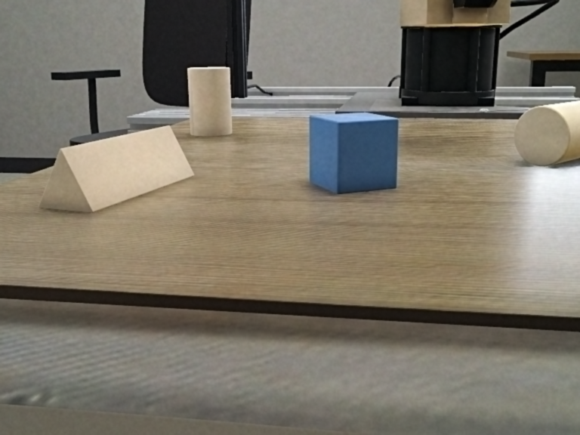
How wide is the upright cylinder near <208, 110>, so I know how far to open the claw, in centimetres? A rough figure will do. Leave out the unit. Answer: 3
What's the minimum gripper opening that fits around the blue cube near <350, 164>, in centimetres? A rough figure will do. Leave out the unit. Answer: 4
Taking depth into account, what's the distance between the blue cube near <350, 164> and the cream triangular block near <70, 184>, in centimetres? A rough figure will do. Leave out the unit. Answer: 11
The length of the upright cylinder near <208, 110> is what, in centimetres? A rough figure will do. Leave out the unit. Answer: 5
